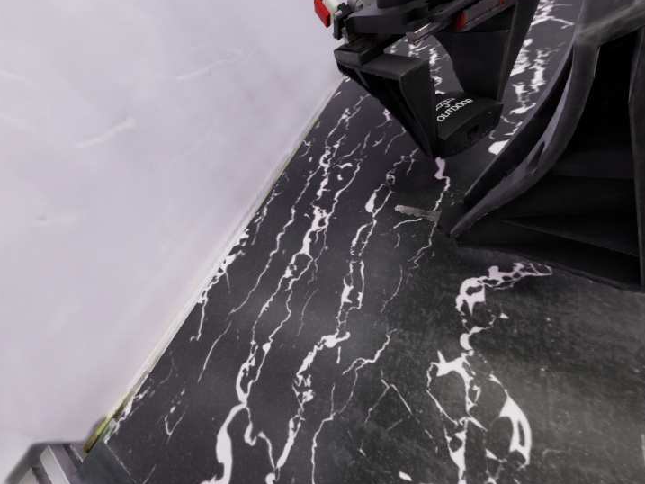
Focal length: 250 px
Question: The black padlock at column 457, row 118 — depth? Use millimeters.
Answer: 196mm

Question: Please give distance of the black padlock at column 457, row 118 from the point at column 414, row 450. Use millimeters.
Answer: 227mm

Question: Depth estimate for the key at column 448, row 219, please. Use millimeters.
Answer: 164mm

Question: How far does the point at column 413, row 101 lie from the point of view of this shot? Use millimeters.
Answer: 173mm

Question: Check: the point at column 550, row 187 nearer than 50mm to camera? Return a boolean.
Answer: False

Question: What's the depth to the point at column 482, row 149? Use millimeters.
Answer: 243mm

Question: Please report the distance between the lens and the point at column 480, row 354. Use millimeters.
Answer: 149mm

Question: Which one is deeper in the image, the point at column 271, row 203 or the point at column 414, row 450?
Answer: The point at column 271, row 203

